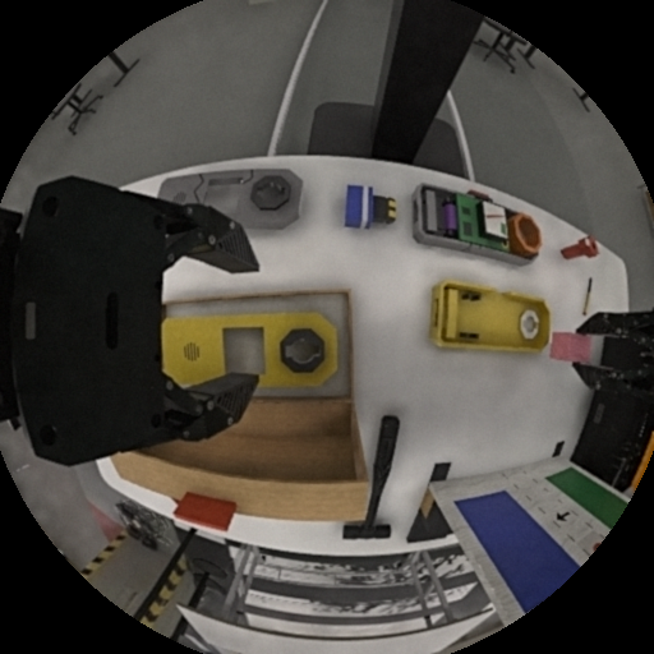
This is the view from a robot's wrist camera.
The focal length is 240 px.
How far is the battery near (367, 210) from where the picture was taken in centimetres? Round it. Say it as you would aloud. twenty-three centimetres
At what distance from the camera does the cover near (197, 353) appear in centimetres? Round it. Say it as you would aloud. twenty-two centimetres
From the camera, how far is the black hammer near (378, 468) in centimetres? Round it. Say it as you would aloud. twenty-four centimetres
